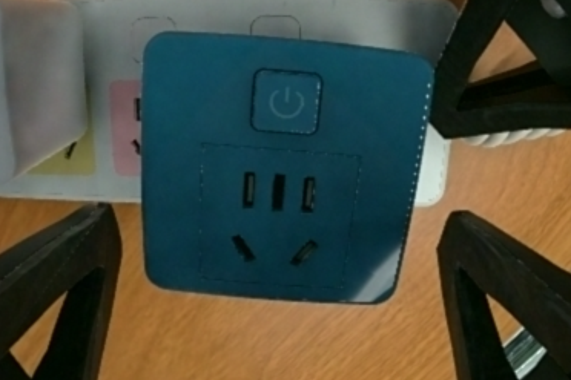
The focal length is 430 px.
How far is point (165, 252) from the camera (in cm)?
9.4
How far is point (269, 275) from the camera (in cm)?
9.6
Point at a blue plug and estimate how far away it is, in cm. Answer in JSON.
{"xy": [323, 193], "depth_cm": 9.1}
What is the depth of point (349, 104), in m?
0.085
